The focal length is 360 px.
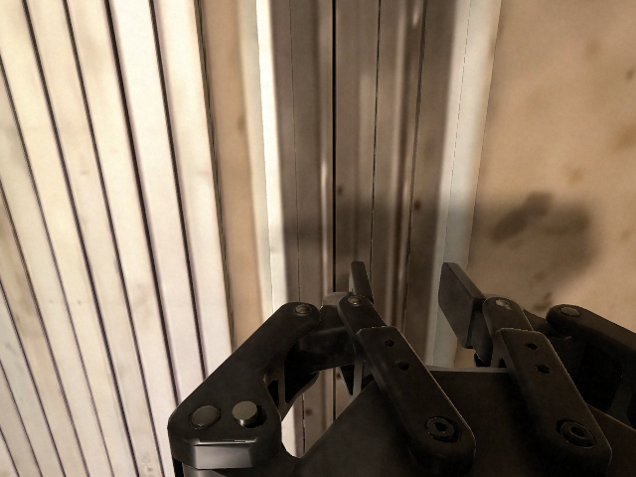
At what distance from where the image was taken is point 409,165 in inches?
8.25

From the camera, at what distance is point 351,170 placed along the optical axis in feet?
0.693

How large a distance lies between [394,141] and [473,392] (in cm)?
15.1

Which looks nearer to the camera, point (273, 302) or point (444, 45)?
point (444, 45)

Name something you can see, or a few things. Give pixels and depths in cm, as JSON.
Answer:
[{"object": "dark bar", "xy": [311, 212], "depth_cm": 22.0}]

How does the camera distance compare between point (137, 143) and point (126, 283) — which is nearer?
point (137, 143)

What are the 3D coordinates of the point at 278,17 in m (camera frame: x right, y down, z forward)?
(-0.021, -0.116, 0.189)

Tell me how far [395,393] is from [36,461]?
0.376 meters

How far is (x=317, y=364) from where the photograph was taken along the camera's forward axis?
0.119 metres

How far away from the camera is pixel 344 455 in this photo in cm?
7.0

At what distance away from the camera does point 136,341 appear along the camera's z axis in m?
0.261

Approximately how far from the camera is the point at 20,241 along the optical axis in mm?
235

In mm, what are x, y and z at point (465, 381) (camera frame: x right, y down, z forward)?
(37, 35, 89)

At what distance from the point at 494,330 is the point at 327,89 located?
149 mm

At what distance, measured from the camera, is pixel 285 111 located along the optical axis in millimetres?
204

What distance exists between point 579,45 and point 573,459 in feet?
0.714

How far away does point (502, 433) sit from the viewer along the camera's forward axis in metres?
0.075

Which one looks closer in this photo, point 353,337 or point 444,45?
point 353,337
